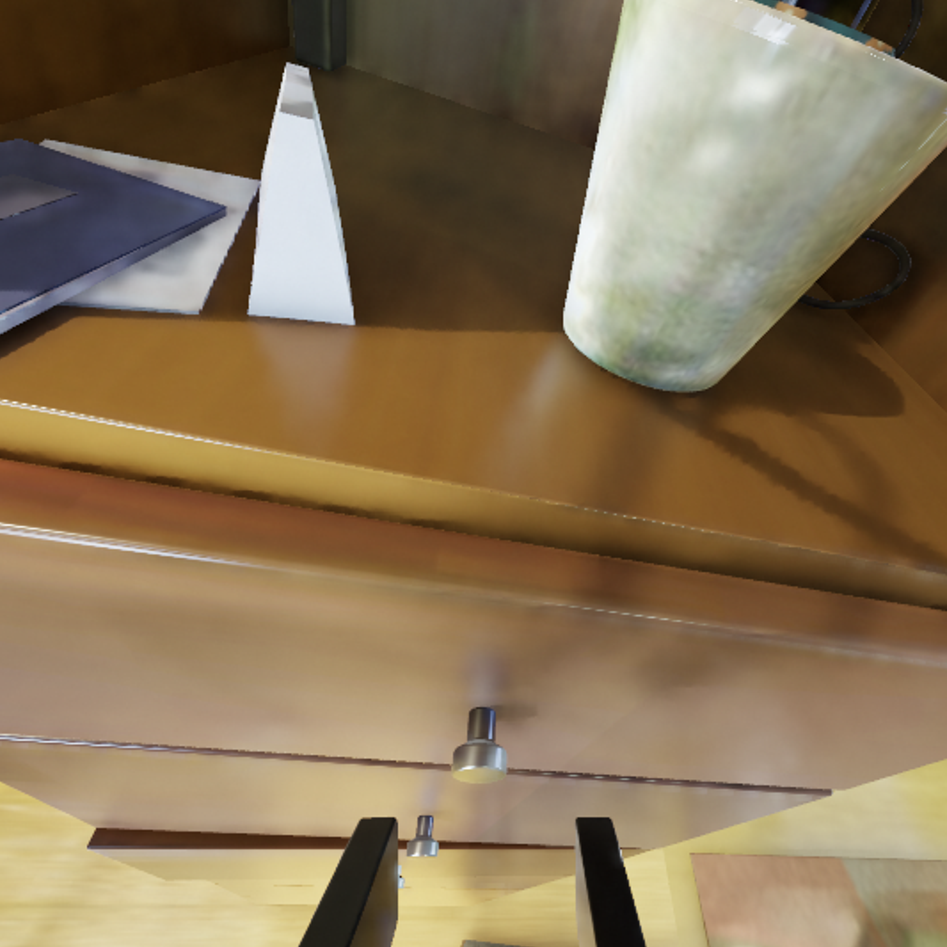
fingertips to the point at 455,96, forward component along the gripper's pointing direction only, in centimetres? Leave out the unit. -> 25.8
Distance from the end of the fingers to the white wedge near 302,183, please. Give it in centimetres. Leave out the unit. -> 14.2
In camera terms, does the TCP go up or down to point at the dark booklet near 77,215? -> up
from the fingertips, is the point at 143,768 under 9 centimeters away
Reply YES or NO. -> NO
How far ahead of your fingertips is the dark booklet near 77,215, counting only the way the gripper faces, in centimetres? Leave out the unit. -> 2.3
Self-check: in my camera frame, up or down to aim at the point at 455,96? -> up
Does aligning the hand with the dark booklet near 77,215 involve moving right? Reply YES or NO. -> NO
Relative to where the hand is now, is the point at 455,96 left or right? -> left
